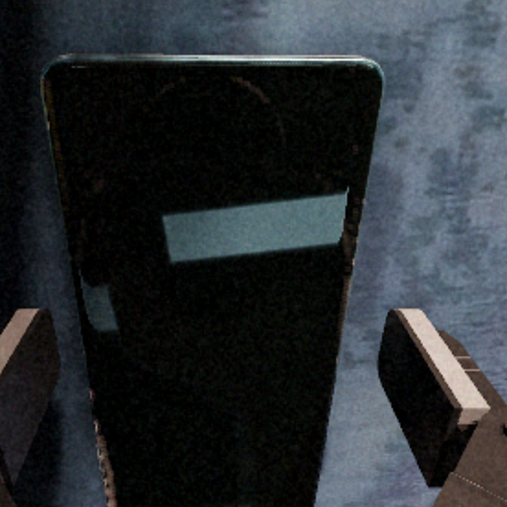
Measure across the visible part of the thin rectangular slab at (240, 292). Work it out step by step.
Real size ≈ 7.5 cm
Endpoints: (73, 292), (350, 292)
Size in the image = 350 - 73 = 277 px
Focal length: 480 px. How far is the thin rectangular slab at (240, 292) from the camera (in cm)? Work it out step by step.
Depth = focal length * real size / size in the image = 480 * 7.5 / 277 = 13.0 cm
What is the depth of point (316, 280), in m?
0.129
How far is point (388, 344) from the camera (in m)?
0.122
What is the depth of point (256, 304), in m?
0.133
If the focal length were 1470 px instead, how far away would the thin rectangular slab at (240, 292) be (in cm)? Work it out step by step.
Depth = focal length * real size / size in the image = 1470 * 7.5 / 277 = 39.8 cm
